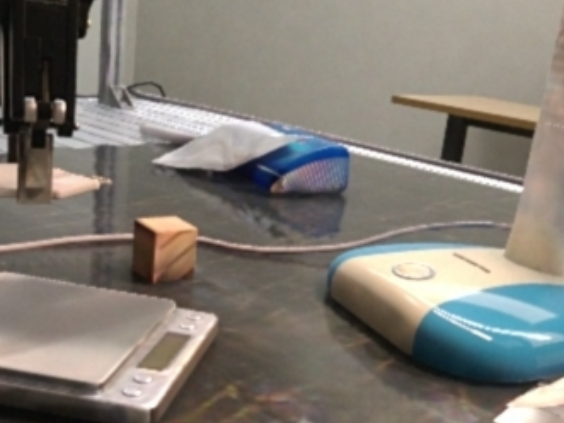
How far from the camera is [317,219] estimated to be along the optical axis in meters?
0.664

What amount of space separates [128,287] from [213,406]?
0.489ft

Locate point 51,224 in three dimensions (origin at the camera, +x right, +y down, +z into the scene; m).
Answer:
(-0.172, 0.010, 0.558)

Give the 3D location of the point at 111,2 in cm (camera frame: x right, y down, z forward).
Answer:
(-26.9, -33.0, 118.9)

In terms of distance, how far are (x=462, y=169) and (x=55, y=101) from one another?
2.464 ft

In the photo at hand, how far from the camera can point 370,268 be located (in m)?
0.439

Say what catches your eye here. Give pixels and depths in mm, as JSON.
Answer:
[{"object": "blue tissue pack", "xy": [229, 144], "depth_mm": 782}, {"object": "silver digital scale", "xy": [69, 369], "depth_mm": 305}, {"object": "small wooden cube", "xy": [154, 249], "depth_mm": 453}]

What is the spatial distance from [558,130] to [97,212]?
363 millimetres

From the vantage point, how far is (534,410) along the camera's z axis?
350mm

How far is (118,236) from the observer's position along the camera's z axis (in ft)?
1.746

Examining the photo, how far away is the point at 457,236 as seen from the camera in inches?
26.05

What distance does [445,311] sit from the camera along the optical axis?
0.388 meters

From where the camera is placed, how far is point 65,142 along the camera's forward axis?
0.883 m

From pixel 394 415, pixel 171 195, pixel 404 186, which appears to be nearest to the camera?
pixel 394 415

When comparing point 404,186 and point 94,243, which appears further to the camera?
point 404,186

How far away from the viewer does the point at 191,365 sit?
343 millimetres

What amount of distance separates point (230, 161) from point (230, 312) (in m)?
0.349

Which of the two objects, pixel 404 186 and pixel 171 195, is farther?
pixel 404 186
